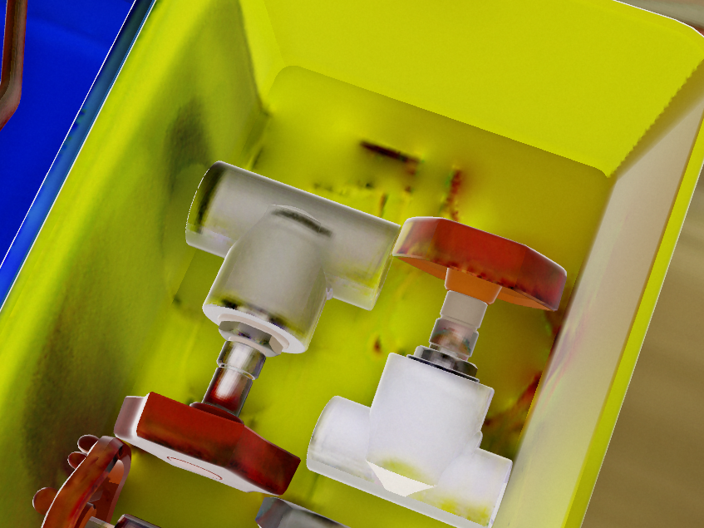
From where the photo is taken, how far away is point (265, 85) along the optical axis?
0.406 m

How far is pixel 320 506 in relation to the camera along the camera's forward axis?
0.370 m

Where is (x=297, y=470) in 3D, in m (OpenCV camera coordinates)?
(-0.019, 0.073, 0.374)

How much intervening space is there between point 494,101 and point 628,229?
75 mm

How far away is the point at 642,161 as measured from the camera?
14.05 inches

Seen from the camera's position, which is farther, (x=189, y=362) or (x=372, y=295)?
(x=189, y=362)

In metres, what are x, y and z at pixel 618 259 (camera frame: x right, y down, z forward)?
(0.088, -0.002, 0.337)

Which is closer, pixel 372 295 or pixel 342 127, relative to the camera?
pixel 372 295

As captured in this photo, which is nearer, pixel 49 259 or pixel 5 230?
pixel 49 259

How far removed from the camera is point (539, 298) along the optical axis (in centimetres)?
33.9

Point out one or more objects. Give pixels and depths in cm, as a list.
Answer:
- white stop valve (387, 457): 33.7 cm
- grey plastic stop valve (243, 214): 36.2 cm

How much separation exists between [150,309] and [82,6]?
0.136 m

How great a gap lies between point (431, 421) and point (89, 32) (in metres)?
0.216

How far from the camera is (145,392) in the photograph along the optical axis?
1.266 feet

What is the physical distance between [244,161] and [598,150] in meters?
0.135

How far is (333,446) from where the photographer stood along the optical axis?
34.6 cm

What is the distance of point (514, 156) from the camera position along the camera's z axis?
39.5 cm

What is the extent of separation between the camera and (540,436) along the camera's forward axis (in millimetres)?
343
